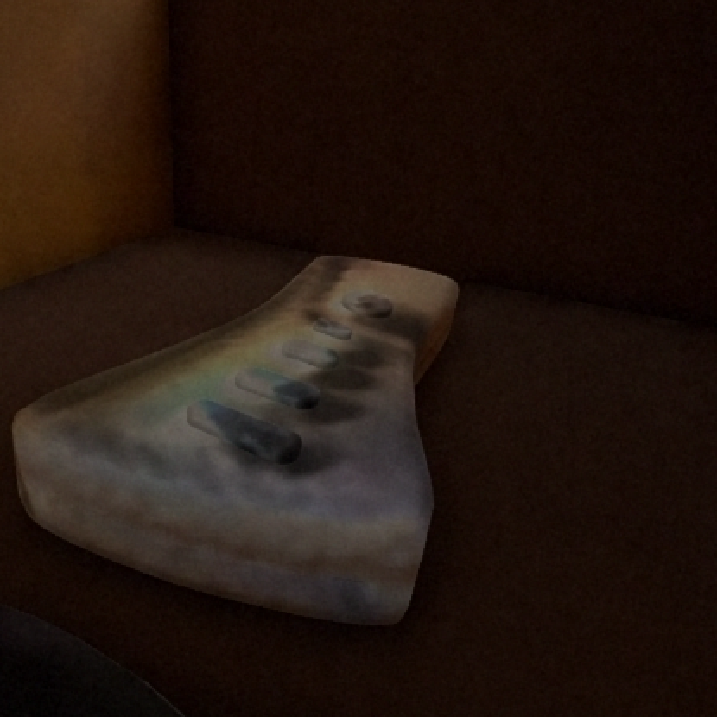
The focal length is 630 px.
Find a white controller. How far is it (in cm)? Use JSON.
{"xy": [287, 472], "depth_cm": 8.5}
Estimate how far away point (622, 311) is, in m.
0.230
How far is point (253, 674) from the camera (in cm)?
8.1
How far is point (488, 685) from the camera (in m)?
0.083
